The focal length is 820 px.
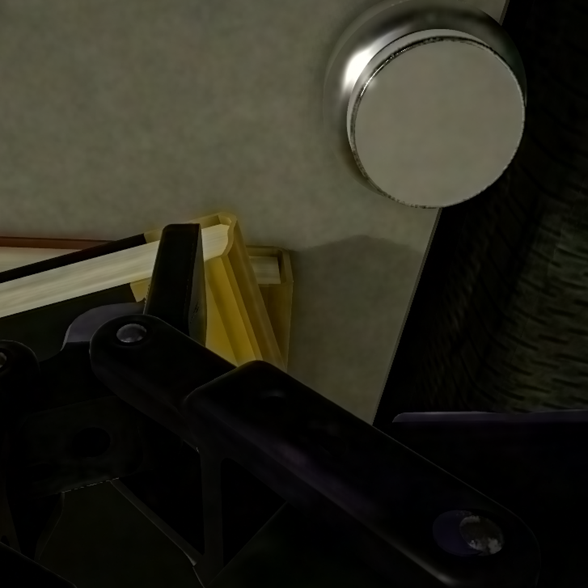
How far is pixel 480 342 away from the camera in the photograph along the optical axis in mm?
518

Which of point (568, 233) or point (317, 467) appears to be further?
point (568, 233)

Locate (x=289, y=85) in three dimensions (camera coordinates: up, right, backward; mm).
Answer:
(89, -2, -352)

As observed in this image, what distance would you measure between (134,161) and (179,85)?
40 mm

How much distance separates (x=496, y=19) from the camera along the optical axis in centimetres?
34.3

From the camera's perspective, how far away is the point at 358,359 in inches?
16.52

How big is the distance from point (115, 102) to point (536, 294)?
0.259 meters

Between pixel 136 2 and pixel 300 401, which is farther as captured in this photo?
pixel 136 2

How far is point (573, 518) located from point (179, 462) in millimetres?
60

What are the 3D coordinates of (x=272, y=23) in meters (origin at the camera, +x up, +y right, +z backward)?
(0.111, -0.009, -0.340)

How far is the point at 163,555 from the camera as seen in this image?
14.12 inches

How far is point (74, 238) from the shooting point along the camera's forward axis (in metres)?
0.381

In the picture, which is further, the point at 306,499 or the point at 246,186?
the point at 246,186

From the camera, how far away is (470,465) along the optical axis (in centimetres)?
9.3

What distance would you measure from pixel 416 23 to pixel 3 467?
0.811 ft

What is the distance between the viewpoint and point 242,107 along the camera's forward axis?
13.99 inches

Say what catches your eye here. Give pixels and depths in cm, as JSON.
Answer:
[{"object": "round silver container", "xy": [444, 92], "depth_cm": 29.2}]

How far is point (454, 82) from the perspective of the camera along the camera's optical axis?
0.952ft
